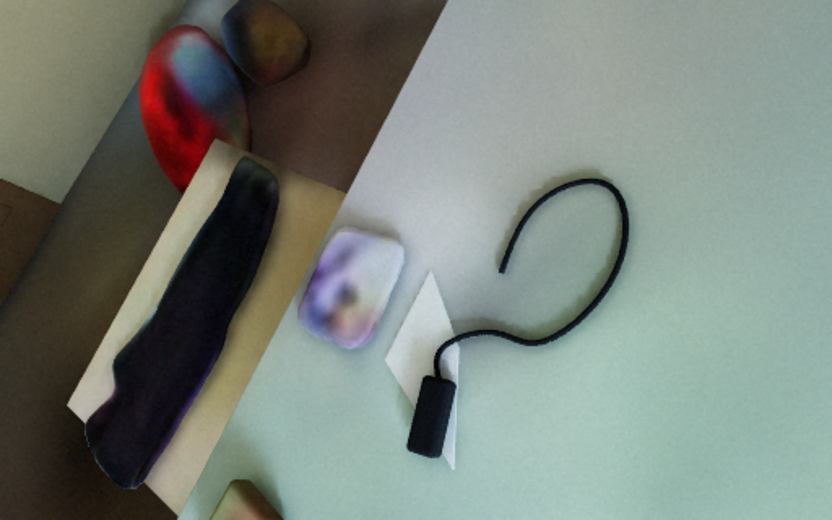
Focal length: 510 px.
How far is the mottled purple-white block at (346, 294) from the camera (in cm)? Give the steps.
True size ≈ 12.9 cm
Edges: (328, 340), (373, 232)
Size in the image = √((373 − 328)² + (340 − 232)²) = 117 px
Depth = focal length × true size ÷ size in the image = 510 × 12.9 ÷ 117 = 56.2 cm
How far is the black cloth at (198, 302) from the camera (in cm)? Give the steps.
True size ≈ 59.1 cm
Edges: (102, 468), (274, 174)
Size in the image = √((274 − 102)² + (468 − 174)²) = 341 px
Depth = focal length × true size ÷ size in the image = 510 × 59.1 ÷ 341 = 88.4 cm
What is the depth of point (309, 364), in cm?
57.7
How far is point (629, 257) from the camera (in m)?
0.46
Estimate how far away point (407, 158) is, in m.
0.62
